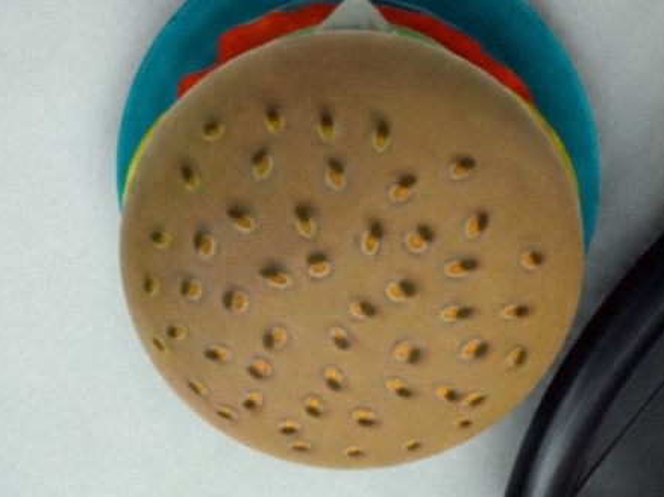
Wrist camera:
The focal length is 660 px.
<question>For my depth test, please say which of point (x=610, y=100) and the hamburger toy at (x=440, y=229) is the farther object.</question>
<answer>point (x=610, y=100)</answer>
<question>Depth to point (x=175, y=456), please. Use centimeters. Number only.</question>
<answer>17.1</answer>
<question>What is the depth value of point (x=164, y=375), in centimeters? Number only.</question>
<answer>9.8</answer>
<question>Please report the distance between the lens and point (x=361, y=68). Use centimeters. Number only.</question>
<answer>8.3</answer>
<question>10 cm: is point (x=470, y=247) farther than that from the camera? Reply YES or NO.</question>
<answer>NO</answer>
